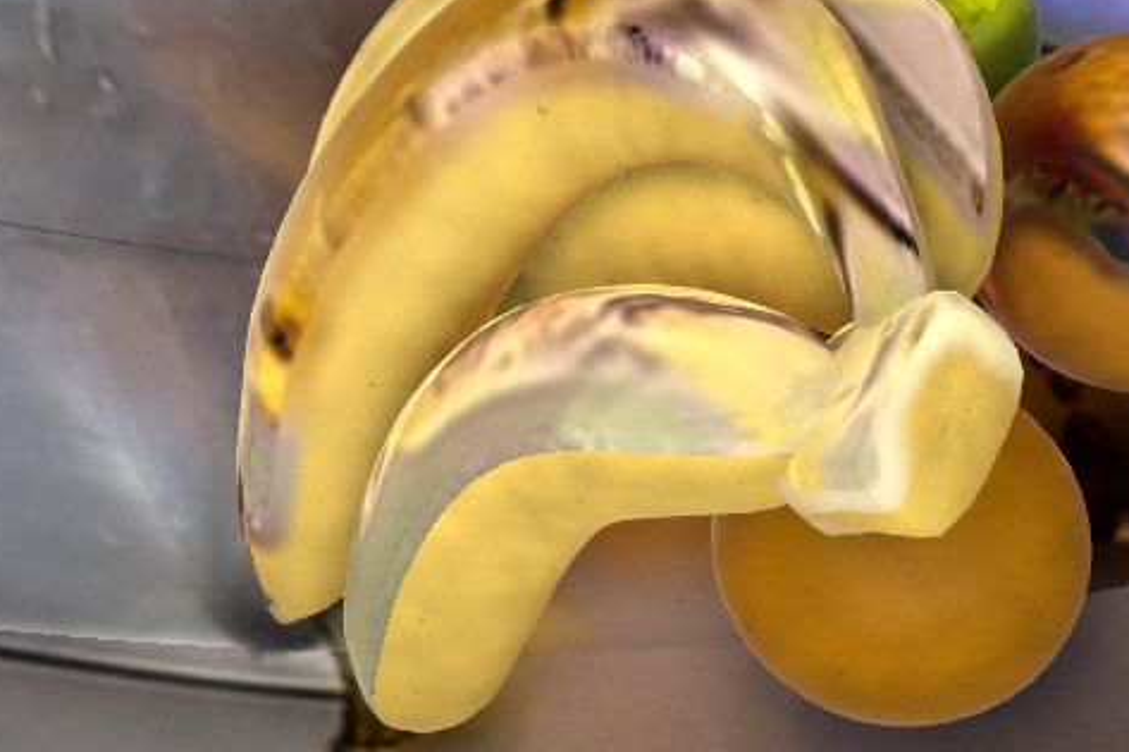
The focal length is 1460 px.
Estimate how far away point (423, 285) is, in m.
0.230
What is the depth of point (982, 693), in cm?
23.0
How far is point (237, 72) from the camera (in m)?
0.378
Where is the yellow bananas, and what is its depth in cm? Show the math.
Location: (631, 211)
Opposite edges: (241, 410), (992, 116)
Size in the image = √((992 − 241)² + (410 − 116)²) = 806 px
True size ≈ 12.9 cm
Distance from the camera = focal length × true size ÷ size in the image = 1460 × 12.9 ÷ 806 = 23.4 cm
